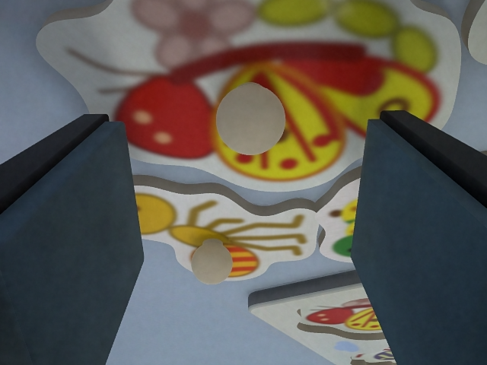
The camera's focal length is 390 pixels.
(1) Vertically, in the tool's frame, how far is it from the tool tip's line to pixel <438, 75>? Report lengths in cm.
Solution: About 2.0 centimeters up.
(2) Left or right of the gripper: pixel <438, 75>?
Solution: Right, as far as I can tell.
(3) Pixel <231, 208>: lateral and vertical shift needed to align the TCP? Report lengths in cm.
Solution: Slide 0.3 centimeters to the left and 1.8 centimeters down.
